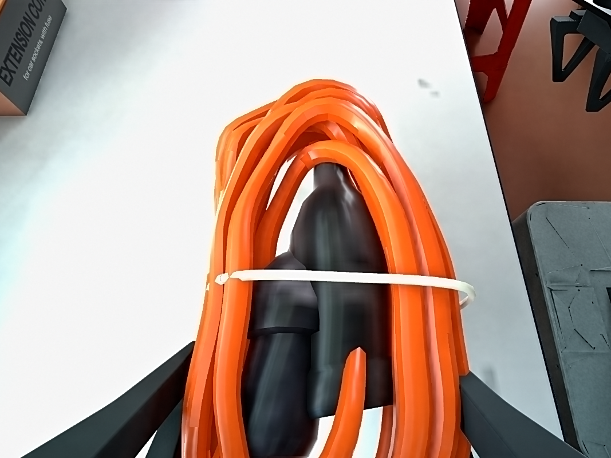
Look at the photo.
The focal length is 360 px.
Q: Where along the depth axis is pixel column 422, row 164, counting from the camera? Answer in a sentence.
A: From the lens, pixel column 422, row 164 is about 22.2 centimetres away.
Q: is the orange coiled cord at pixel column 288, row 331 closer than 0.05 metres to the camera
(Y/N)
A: N
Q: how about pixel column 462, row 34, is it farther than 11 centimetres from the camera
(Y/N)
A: Y
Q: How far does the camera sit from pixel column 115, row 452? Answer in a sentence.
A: The estimated depth of pixel column 115, row 452 from the camera is 6.8 centimetres.
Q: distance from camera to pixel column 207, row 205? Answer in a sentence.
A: The depth of pixel column 207, row 205 is 21.6 centimetres.
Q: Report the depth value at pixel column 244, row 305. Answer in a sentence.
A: Seen from the camera, pixel column 244, row 305 lies at a depth of 8.5 centimetres.
